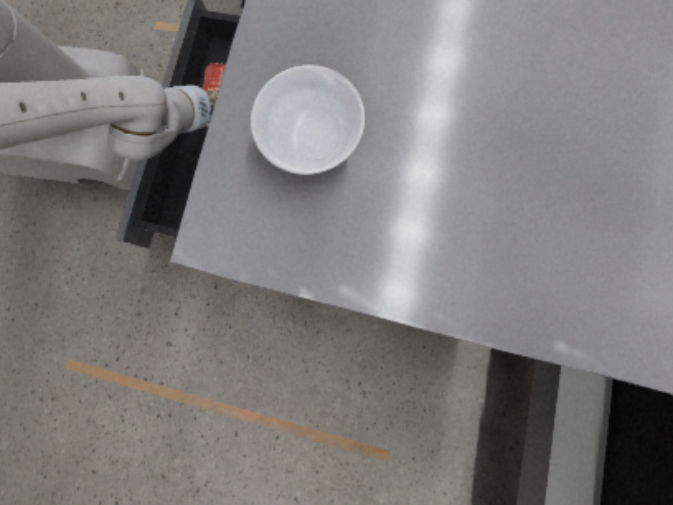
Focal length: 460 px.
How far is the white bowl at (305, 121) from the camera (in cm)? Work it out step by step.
True span ≈ 12.9 cm
Opposite edges: (268, 159), (347, 80)
Apparent span = √((347 − 268)² + (159 − 80)²) = 112 px
Distance = focal length × true span / apparent span = 460 × 12.9 / 112 = 53.0 cm
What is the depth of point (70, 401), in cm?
145.8
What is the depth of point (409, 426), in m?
1.324
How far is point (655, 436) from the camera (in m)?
0.772
